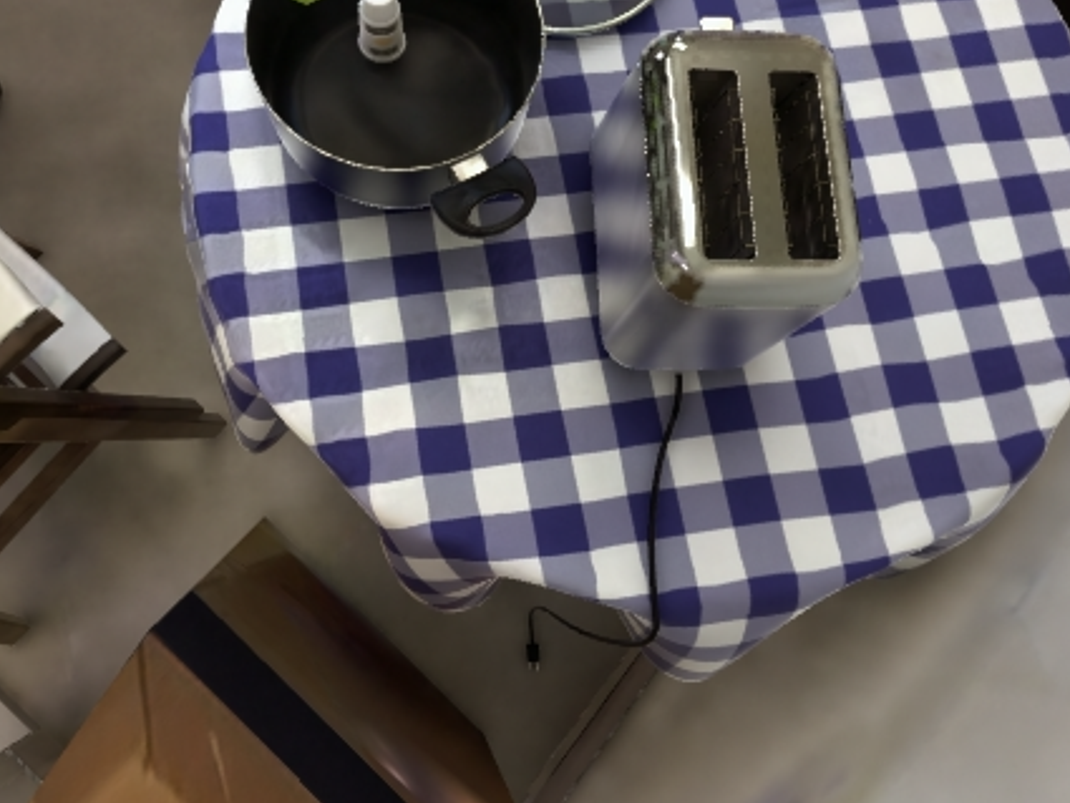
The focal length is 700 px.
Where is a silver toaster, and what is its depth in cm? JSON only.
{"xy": [686, 252], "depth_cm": 46.1}
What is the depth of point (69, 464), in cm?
92.0
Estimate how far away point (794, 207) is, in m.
0.529
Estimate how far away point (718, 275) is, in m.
0.460
